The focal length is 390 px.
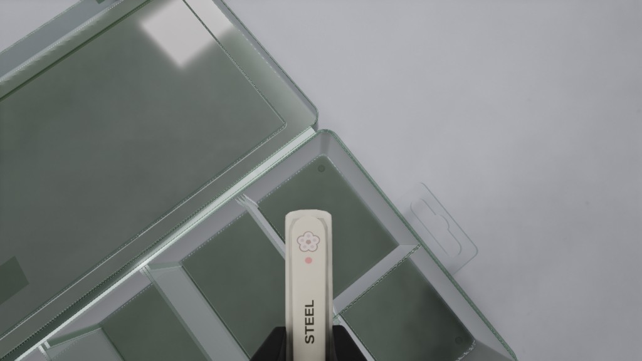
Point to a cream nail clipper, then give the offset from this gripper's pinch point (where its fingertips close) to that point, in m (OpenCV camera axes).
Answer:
(313,309), offset (0.001, -0.010, -0.003)

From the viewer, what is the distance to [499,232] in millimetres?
206

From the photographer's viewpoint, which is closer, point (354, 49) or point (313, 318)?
point (313, 318)

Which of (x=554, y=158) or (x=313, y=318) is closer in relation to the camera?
(x=313, y=318)

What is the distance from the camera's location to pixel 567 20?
22.6 centimetres

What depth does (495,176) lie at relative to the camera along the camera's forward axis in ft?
0.69

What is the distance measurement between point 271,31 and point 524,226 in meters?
0.17

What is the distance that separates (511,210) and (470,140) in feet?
0.14

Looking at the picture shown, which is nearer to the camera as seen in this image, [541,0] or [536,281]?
[536,281]

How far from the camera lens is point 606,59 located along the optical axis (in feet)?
0.73

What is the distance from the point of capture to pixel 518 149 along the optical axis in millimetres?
213

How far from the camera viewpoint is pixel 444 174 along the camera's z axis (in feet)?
0.69

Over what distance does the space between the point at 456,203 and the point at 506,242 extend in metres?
0.03

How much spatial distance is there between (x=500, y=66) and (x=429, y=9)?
5.3 cm

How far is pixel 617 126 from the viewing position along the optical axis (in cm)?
21.7

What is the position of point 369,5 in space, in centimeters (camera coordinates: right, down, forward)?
(2.8, -10.1, 22.3)

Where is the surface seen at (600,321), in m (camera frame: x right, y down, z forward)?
(0.144, 0.073, 0.200)

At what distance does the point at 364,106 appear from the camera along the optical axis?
0.702 feet
